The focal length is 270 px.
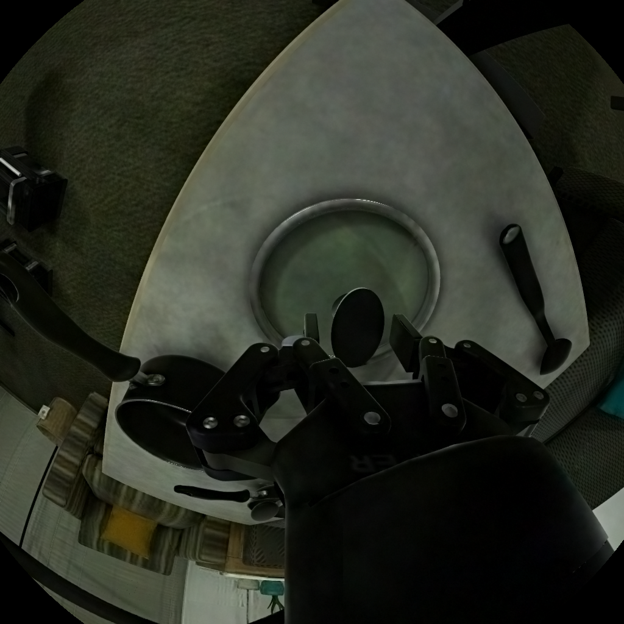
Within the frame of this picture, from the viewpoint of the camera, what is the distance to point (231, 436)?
2.77 inches

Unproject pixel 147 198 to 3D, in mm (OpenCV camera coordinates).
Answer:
(-426, -293, 556)

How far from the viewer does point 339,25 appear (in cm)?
9.9

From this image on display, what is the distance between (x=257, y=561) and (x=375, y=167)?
131.7 cm

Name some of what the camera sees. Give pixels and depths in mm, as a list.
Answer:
- big black spoon (556, 349): 232 mm
- small black saucepan (171, 379): 208 mm
- small black frying pan (256, 495): 412 mm

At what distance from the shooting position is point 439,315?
0.23m

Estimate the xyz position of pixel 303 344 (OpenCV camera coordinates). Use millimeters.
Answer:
(-4, 15, 120)

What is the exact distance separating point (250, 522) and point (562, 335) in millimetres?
1011

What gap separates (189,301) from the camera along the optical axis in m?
0.21

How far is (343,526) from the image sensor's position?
0.111 ft

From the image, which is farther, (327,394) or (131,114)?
(131,114)

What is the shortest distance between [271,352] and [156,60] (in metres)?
0.75

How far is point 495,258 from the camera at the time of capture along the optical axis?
19.4cm

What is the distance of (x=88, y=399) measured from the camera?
3.076ft

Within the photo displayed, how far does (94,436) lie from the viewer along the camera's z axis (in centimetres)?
85.5

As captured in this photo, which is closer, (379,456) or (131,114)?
(379,456)

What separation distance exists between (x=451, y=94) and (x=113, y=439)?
68.0 centimetres
